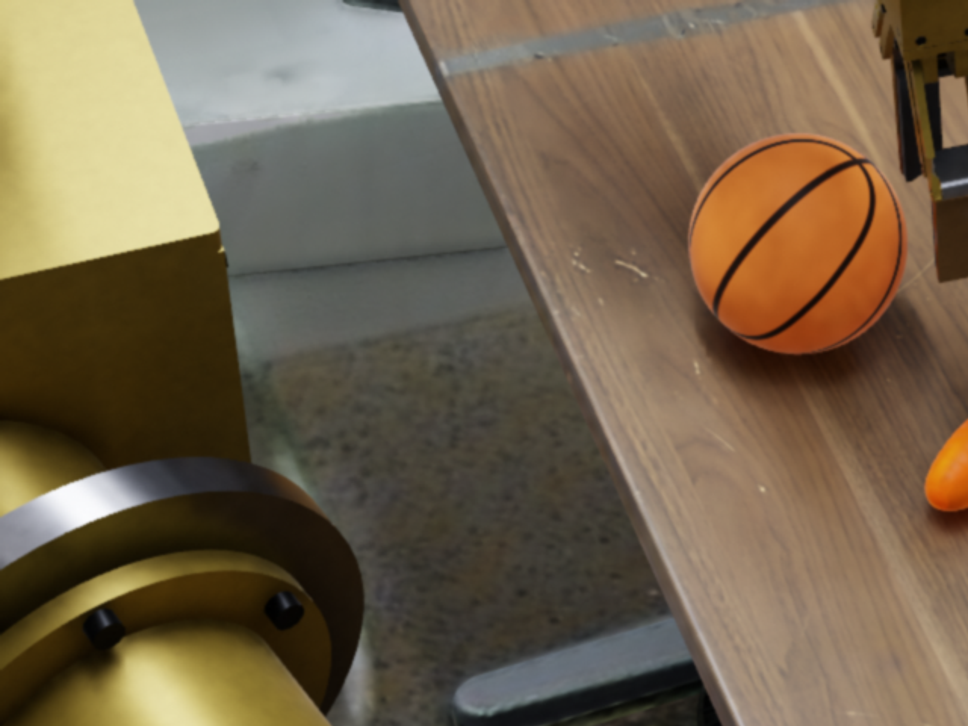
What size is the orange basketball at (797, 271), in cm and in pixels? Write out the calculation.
True size: about 11.5 cm
Opposite edges: (797, 133), (797, 353)
Size in pixels = 353 - 133 = 220 px
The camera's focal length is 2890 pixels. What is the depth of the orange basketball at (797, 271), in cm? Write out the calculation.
Depth = focal length * true size / size in pixels = 2890 * 11.5 / 220 = 151.1 cm
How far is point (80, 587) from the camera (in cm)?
78.6
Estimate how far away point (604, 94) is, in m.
1.695
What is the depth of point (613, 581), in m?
2.584
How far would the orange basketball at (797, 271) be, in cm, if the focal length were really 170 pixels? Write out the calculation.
Depth = focal length * true size / size in pixels = 170 * 11.5 / 220 = 8.9 cm
